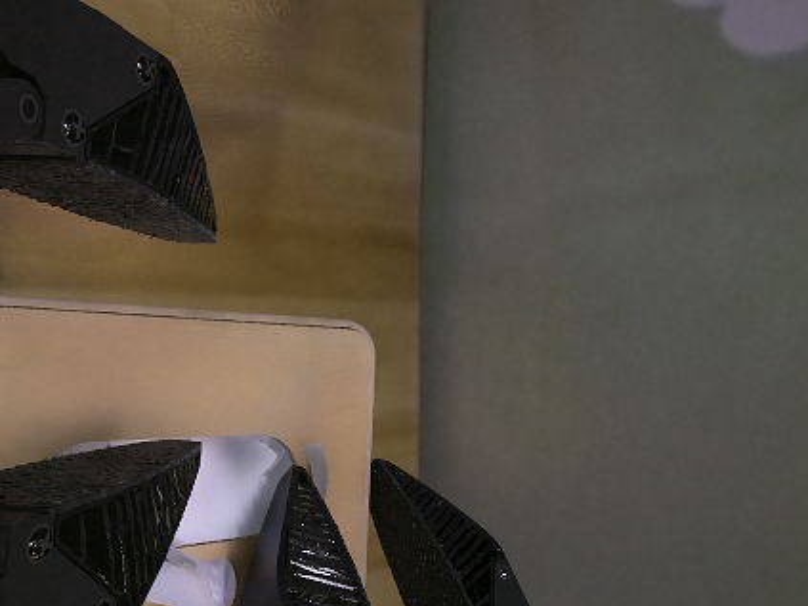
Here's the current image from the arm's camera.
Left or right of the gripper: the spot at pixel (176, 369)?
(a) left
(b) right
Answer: (a)
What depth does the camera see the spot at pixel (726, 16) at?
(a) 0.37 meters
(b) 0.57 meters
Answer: (a)
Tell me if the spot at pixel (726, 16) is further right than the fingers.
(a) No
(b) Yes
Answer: (b)
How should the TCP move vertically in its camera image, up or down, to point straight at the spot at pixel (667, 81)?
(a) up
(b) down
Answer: (a)
